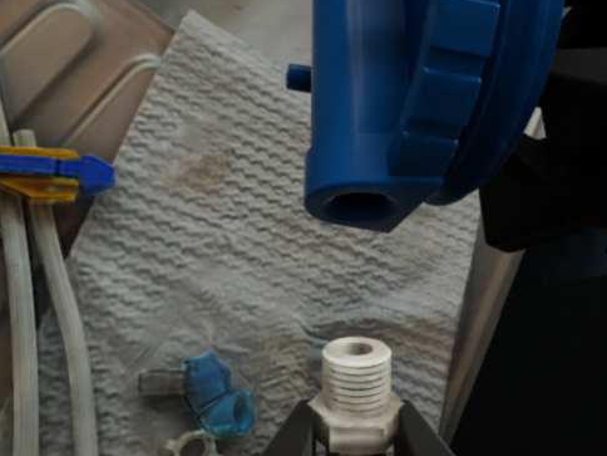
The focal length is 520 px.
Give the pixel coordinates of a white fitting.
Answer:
[356,405]

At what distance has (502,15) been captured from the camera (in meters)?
0.106

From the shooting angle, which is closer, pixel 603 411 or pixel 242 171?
pixel 242 171

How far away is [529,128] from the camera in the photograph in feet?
1.240

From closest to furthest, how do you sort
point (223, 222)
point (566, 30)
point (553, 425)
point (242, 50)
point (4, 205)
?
1. point (566, 30)
2. point (4, 205)
3. point (223, 222)
4. point (242, 50)
5. point (553, 425)

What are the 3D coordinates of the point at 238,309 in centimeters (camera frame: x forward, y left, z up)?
(26.7, 3.2, -4.1)

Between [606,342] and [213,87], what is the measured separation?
5.575ft

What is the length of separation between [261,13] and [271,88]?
0.250m

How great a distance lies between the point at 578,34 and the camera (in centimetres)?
16.2

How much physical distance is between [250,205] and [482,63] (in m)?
0.191

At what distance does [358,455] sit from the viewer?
98mm

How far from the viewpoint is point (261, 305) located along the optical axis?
271mm

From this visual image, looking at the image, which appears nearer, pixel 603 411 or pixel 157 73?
pixel 157 73

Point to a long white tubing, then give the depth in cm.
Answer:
(44,249), 23.5 cm

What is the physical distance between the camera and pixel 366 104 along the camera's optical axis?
0.124 meters

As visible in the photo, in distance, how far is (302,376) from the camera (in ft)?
0.888

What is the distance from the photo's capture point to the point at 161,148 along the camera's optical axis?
0.270m

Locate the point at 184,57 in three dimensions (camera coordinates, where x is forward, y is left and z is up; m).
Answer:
(0.285, 0.063, 0.092)

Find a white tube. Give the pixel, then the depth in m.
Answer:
[26, 420], 0.214 m
